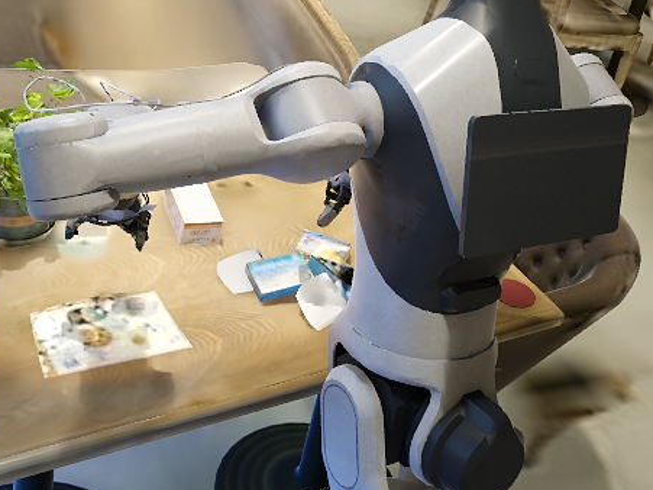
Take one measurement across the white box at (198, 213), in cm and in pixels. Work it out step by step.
Actual size ~ 9.4 cm
Opposite edges: (171, 224), (217, 206)
Size in pixels = sqrt((217 - 171)**2 + (224 - 206)**2) = 49 px
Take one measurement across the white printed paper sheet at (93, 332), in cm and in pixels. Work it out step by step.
Actual size ~ 22.2 cm
Opposite edges: (36, 344), (170, 317)
Size in pixels = sqrt((170 - 36)**2 + (344 - 317)**2) = 137 px
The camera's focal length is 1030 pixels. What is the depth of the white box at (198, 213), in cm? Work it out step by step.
Depth = focal length * actual size / size in pixels = 1030 * 9.4 / 49 = 197.6 cm
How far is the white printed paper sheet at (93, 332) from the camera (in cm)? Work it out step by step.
Depth = focal length * actual size / size in pixels = 1030 * 22.2 / 137 = 166.9 cm
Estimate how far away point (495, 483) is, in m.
1.43
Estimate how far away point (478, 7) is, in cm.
126.9
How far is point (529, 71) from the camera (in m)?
1.28
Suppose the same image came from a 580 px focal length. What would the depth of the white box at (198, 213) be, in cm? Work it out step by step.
Depth = focal length * actual size / size in pixels = 580 * 9.4 / 49 = 111.3 cm
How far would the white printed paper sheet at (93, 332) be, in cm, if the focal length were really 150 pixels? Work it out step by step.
Depth = focal length * actual size / size in pixels = 150 * 22.2 / 137 = 24.3 cm
